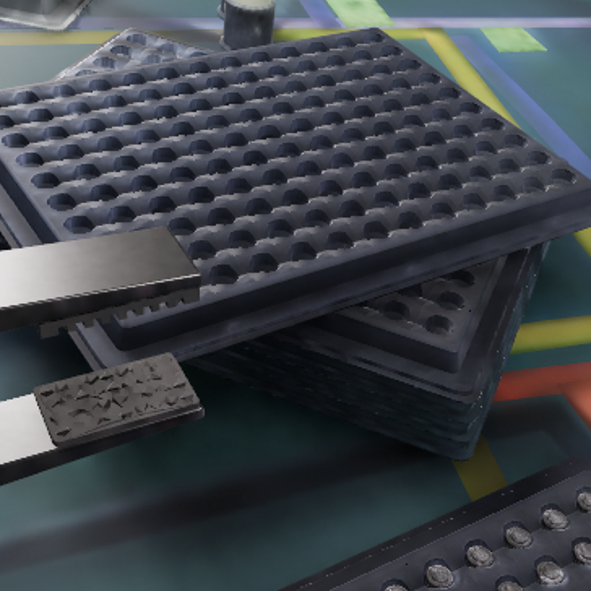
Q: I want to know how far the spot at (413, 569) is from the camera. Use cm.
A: About 36.2 cm
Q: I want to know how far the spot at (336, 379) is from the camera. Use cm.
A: About 41.9 cm
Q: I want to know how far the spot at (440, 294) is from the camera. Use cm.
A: About 43.4 cm
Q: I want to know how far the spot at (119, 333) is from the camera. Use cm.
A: About 37.9 cm
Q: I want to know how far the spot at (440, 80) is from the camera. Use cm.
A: About 56.8 cm
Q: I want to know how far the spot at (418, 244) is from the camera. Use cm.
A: About 44.3 cm
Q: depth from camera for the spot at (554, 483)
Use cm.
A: About 41.5 cm
